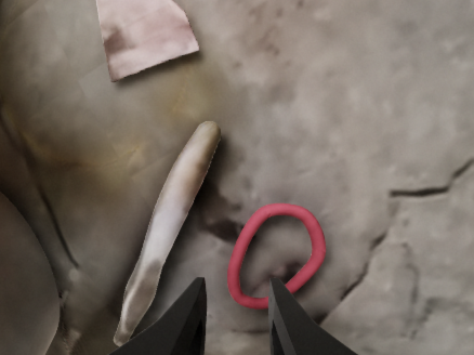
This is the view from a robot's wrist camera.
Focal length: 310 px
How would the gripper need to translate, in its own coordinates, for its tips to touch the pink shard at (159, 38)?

left by 1.1in; up by 3.3in; forward by 1.4in

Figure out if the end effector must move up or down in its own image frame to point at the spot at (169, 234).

up

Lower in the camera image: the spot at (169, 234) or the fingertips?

the fingertips

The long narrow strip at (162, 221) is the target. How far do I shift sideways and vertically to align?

left by 1.1in; up by 0.7in

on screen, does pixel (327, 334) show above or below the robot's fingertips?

below

